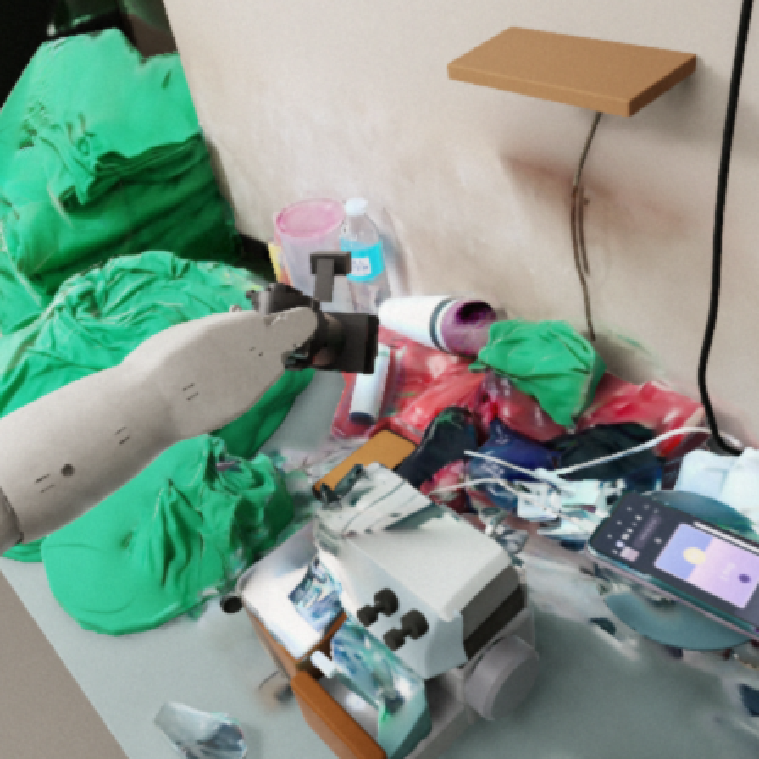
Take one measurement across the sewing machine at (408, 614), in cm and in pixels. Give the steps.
Actual size ≈ 27.0 cm
Endpoints: (326, 484), (476, 721)
Size in the image = sqrt((476 - 326)^2 + (721 - 484)^2) = 280 px
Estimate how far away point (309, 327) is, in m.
0.806
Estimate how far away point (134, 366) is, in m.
0.738
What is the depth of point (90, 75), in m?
1.596
